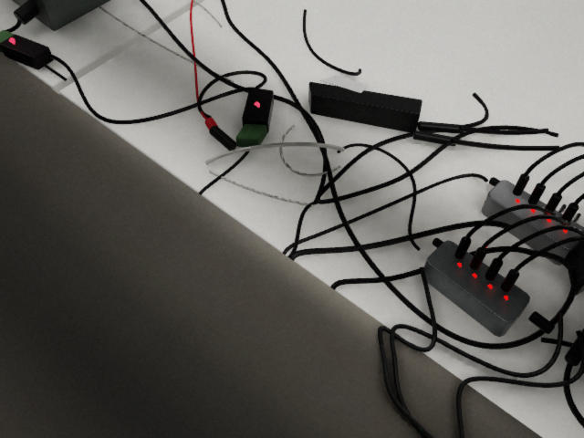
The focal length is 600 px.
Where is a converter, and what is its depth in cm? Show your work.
Location: (15, 49)
Edges: (20, 62), (29, 40)
Apparent size = √((29 − 20)² + (62 − 40)²) = 24 px
Real size ≈ 3.0 cm
Distance = focal length × real size / apparent size = 600 × 3.0 / 24 = 75.0 cm
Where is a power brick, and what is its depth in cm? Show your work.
Location: (346, 99)
Edges: (308, 91), (419, 113)
Apparent size = √((419 − 308)² + (113 − 91)²) = 113 px
Real size ≈ 12.5 cm
Distance = focal length × real size / apparent size = 600 × 12.5 / 113 = 66.4 cm
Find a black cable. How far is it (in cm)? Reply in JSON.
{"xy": [467, 355], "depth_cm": 50.2}
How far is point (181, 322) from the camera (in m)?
0.525
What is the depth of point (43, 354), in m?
0.507
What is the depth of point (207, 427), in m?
0.470
